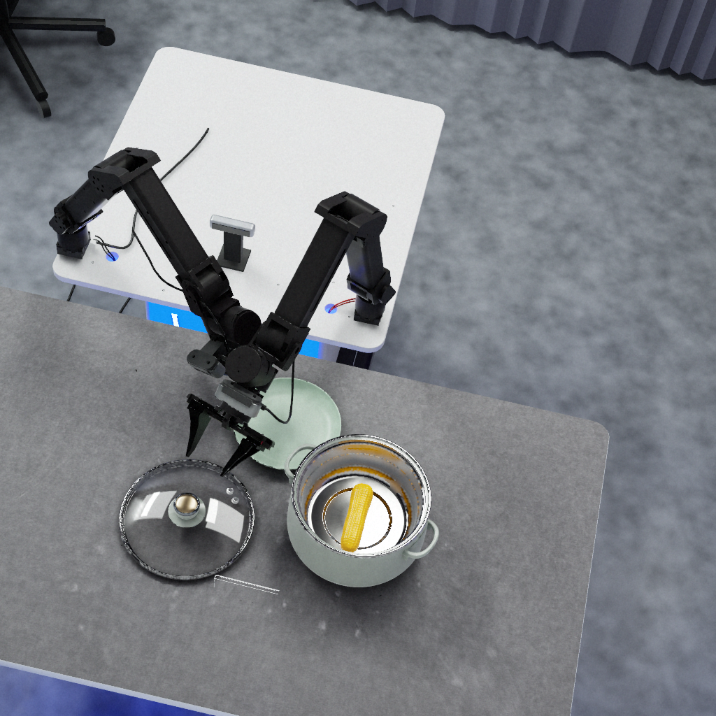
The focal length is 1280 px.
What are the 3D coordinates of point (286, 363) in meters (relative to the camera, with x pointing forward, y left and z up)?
(2.180, 0.122, -0.009)

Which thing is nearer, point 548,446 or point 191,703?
point 191,703

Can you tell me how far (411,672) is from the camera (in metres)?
2.13

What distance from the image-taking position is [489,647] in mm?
2167

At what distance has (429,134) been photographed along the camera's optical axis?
287.3cm

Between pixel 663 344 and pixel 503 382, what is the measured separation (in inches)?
19.05

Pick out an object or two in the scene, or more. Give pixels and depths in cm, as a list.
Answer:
- clear glass lid [192,510]: 220.0 cm
- light green pot [362,461]: 226.7 cm
- yellow corn [357,523]: 218.9 cm

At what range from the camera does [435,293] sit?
3579 millimetres

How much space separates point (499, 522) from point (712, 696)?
988 mm

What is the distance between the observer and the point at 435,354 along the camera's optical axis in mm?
3457

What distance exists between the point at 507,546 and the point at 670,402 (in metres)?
1.30

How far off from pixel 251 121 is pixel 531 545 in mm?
1165

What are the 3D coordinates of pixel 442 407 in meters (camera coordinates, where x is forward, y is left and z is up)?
(2.442, -0.161, -0.094)

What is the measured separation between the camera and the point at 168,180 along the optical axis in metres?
2.72

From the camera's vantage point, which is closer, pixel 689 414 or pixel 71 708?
pixel 71 708

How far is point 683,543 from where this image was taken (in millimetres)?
3186

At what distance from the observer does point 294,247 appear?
2.65 meters

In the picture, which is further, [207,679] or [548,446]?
[548,446]
